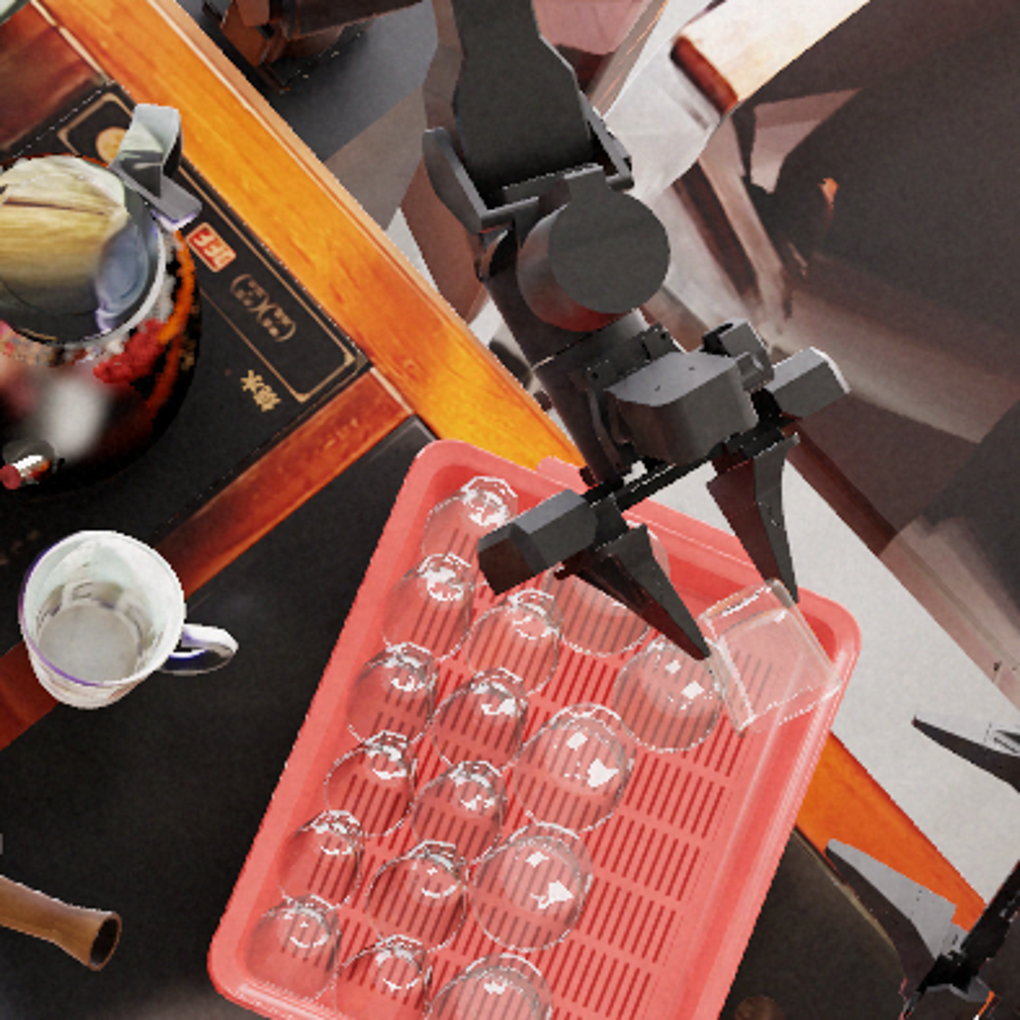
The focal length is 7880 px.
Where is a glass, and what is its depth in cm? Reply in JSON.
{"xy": [785, 682], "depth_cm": 363.3}
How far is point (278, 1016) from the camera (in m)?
3.747
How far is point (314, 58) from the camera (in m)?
3.945
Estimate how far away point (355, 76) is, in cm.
396.7
